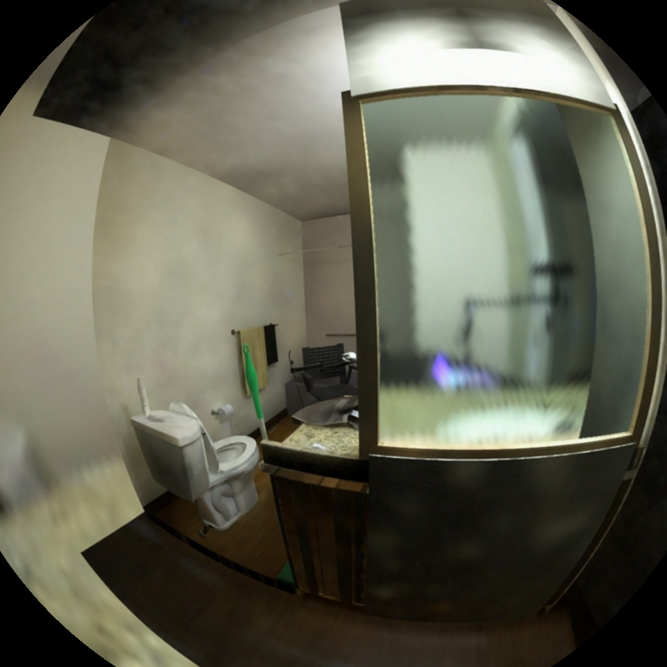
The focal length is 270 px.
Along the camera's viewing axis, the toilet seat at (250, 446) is 1.614 m out.
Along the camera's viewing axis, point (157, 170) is 1.379 m out.
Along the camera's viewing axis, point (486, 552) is 0.548 m out.
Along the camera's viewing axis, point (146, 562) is 0.879 m out.
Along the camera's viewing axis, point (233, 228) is 2.234 m out.
